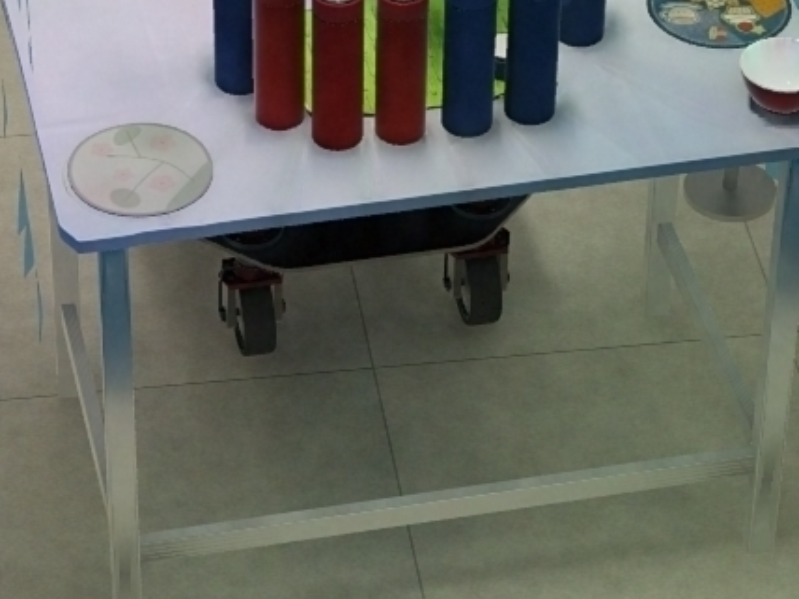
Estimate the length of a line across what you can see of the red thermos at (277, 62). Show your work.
True size ≈ 6.3 cm
Opposite edges: (253, 62), (305, 62)
Size in the image = 305 - 253 = 52 px
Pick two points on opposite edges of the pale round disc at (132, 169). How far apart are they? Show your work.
True size ≈ 17.5 cm
Opposite edges: (67, 169), (212, 169)
Size in the image = 212 - 67 = 145 px
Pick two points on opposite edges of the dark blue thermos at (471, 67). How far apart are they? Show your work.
True size ≈ 6.2 cm
Opposite edges: (442, 66), (494, 68)
Size in the image = √((494 - 442)² + (68 - 66)²) = 52 px
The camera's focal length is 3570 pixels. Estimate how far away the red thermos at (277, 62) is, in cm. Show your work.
Depth = focal length × true size / size in the image = 3570 × 6.3 / 52 = 432.5 cm
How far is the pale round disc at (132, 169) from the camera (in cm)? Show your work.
Depth = focal length × true size / size in the image = 3570 × 17.5 / 145 = 430.9 cm
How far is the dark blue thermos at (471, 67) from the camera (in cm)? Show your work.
Depth = focal length × true size / size in the image = 3570 × 6.2 / 52 = 425.7 cm
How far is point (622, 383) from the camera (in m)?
5.08
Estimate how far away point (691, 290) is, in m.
4.97
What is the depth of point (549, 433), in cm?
499.5
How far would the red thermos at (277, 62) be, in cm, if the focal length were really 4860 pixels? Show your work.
Depth = focal length × true size / size in the image = 4860 × 6.3 / 52 = 588.8 cm
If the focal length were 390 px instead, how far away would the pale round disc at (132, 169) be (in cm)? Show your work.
Depth = focal length × true size / size in the image = 390 × 17.5 / 145 = 47.1 cm
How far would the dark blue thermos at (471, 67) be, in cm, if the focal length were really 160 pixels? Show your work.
Depth = focal length × true size / size in the image = 160 × 6.2 / 52 = 19.1 cm
